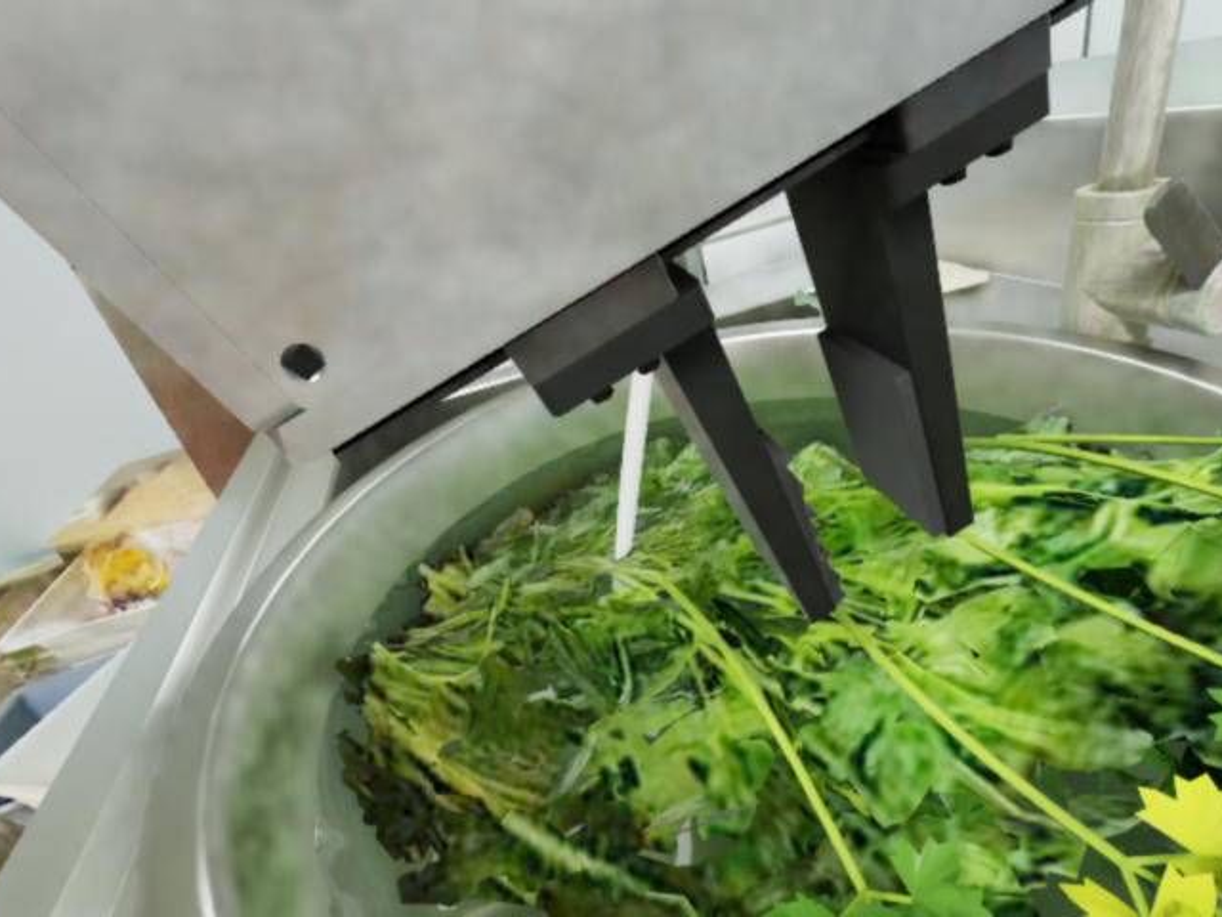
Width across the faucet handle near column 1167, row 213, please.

2.3 centimeters.

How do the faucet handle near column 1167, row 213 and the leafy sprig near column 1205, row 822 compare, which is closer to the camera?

The leafy sprig.

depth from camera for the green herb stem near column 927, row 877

12.5 centimeters.

